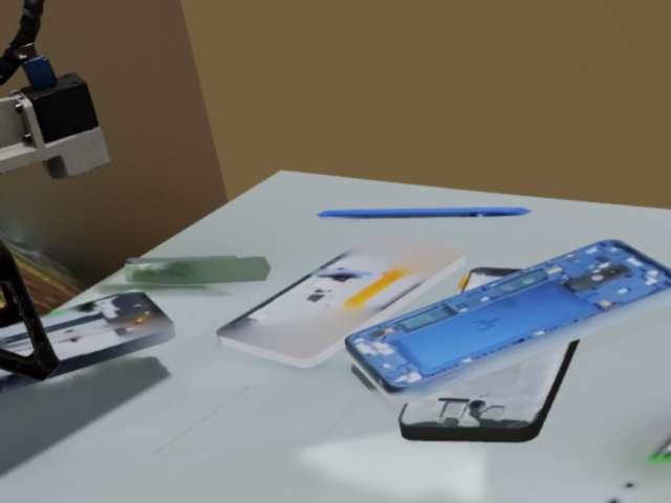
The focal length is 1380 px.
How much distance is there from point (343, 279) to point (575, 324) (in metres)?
0.180

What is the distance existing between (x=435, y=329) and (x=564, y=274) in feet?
0.278

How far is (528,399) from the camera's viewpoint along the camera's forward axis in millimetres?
660

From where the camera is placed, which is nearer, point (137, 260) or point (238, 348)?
point (238, 348)

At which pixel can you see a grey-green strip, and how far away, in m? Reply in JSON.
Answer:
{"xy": [165, 267], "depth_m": 0.887}

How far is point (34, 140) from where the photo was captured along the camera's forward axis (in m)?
0.681

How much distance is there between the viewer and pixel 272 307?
0.819 meters

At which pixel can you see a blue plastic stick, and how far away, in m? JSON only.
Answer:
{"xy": [511, 212], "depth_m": 0.890}

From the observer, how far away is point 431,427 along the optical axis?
0.654 m

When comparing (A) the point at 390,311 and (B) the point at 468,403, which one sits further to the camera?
(A) the point at 390,311

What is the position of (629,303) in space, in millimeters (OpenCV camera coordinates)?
(152, 27, 711)

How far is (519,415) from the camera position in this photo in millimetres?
648

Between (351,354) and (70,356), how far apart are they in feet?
0.477

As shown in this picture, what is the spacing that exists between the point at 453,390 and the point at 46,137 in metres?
0.238

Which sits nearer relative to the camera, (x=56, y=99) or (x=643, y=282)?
(x=56, y=99)

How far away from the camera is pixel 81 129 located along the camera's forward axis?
692 mm

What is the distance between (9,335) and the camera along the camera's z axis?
74.3cm

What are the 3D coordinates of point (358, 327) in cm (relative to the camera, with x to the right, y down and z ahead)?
(1.3, 4.3, 77.3)

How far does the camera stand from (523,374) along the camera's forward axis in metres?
0.683
